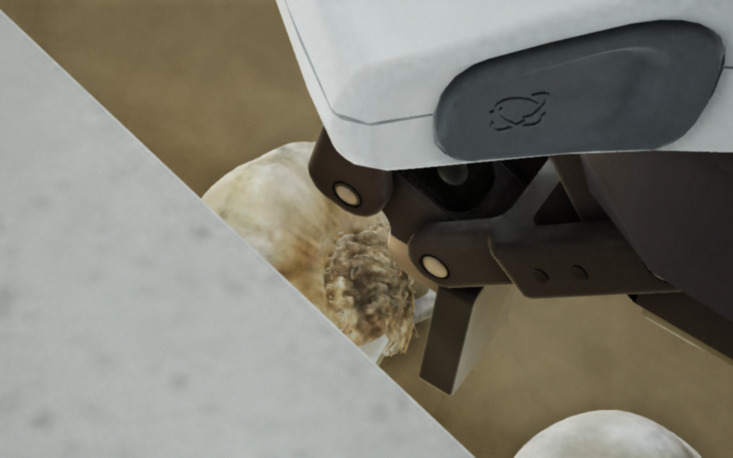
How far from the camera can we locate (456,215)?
0.43m

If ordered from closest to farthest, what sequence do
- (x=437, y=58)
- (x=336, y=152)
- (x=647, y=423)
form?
1. (x=437, y=58)
2. (x=336, y=152)
3. (x=647, y=423)

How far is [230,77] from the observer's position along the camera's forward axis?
0.58 meters

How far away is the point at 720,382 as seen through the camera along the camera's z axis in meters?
0.55

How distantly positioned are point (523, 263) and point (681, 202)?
2.89 inches

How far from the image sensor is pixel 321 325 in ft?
1.15

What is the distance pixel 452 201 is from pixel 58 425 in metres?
0.11

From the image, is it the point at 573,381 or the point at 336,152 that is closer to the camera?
the point at 336,152

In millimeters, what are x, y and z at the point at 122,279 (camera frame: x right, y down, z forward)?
(-34, 7, 353)

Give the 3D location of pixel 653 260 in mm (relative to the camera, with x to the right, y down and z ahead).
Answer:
(39, 4, 346)

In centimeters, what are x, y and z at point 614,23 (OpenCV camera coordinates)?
(2.6, -2.2, 26.8)

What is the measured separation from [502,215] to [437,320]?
0.127 feet

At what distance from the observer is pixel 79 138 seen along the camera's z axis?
1.190 feet

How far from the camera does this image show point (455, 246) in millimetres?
420

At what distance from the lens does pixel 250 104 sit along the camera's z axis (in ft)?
1.91

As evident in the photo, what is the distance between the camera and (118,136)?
36.3 centimetres

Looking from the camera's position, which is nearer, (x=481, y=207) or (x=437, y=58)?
(x=437, y=58)

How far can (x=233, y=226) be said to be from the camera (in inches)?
20.34

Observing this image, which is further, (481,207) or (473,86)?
(481,207)

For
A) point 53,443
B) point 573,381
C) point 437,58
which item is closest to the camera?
point 437,58
